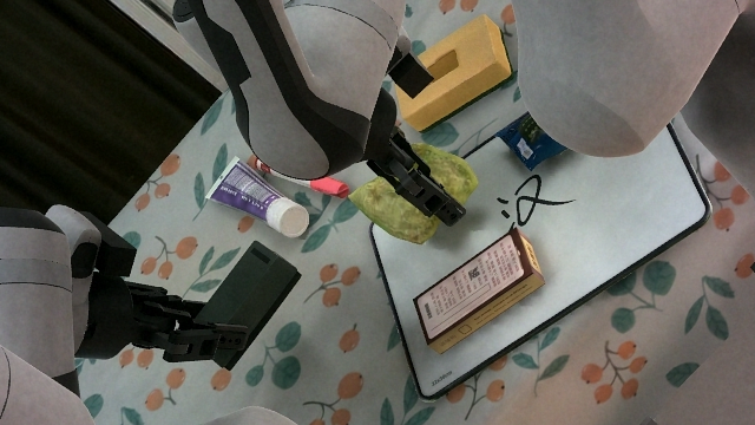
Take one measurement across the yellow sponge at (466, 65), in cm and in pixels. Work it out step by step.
Real size ≈ 11.7 cm
Opposite edges: (400, 107), (504, 42)
Size in the image = √((504 − 400)² + (107 − 42)²) = 123 px
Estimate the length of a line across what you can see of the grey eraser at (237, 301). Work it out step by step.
Real size ≈ 5.7 cm
Opposite edges: (218, 287), (266, 323)
Size in the image = √((266 − 218)² + (323 − 287)²) = 60 px
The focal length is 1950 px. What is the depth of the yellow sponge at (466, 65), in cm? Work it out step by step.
Distance = focal length × real size / size in the image = 1950 × 11.7 / 123 = 185.5 cm
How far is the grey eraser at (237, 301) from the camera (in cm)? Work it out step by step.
Distance = focal length × real size / size in the image = 1950 × 5.7 / 60 = 185.2 cm
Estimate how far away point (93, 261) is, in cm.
161.6
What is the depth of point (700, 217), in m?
1.602
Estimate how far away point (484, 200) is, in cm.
176.5
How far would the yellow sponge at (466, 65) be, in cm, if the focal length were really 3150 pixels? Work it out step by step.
Distance = focal length × real size / size in the image = 3150 × 11.7 / 123 = 299.6 cm
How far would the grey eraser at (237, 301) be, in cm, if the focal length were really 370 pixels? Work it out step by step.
Distance = focal length × real size / size in the image = 370 × 5.7 / 60 = 35.1 cm
